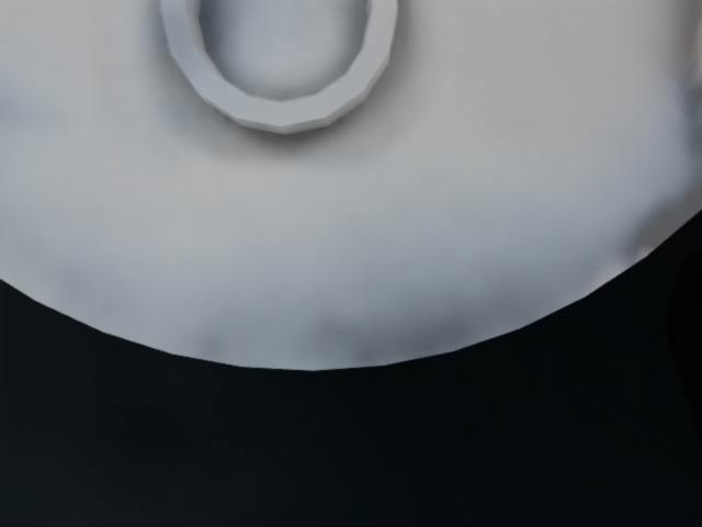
Of pixel (455, 416) and pixel (507, 251), the more distant from the viewpoint is pixel (455, 416).
The depth of pixel (92, 411) is 12.4 cm.
The depth of pixel (352, 272) is 6.1 cm.
From where the picture was taken, pixel (522, 477) is about 12.7 cm away.
